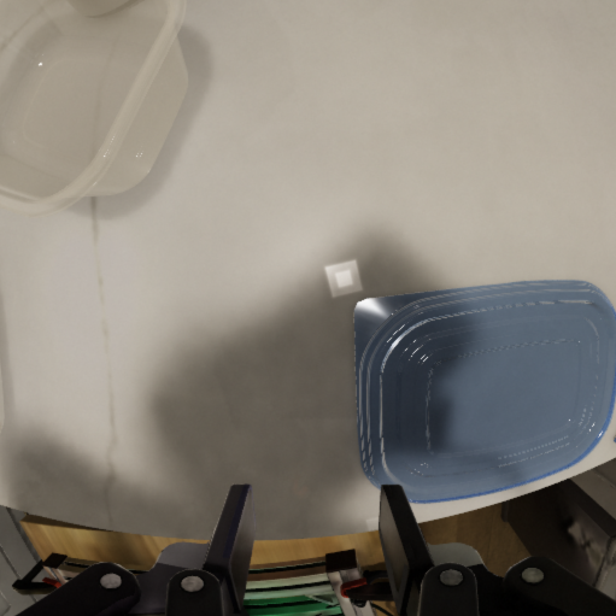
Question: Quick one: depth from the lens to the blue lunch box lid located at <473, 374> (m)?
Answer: The camera sees the blue lunch box lid located at <473, 374> at a depth of 0.167 m.

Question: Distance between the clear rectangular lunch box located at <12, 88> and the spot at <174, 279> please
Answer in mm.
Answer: Measured in 3D, the distance from the clear rectangular lunch box located at <12, 88> to the spot at <174, 279> is 166 mm.

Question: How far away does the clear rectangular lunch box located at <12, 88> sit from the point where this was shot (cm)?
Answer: The camera sees the clear rectangular lunch box located at <12, 88> at a depth of 14.6 cm.

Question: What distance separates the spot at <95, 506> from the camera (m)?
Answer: The range from the camera to the spot at <95, 506> is 0.189 m.

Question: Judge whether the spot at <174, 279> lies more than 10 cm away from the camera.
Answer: yes

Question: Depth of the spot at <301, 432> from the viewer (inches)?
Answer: The distance from the camera to the spot at <301, 432> is 6.9 in.

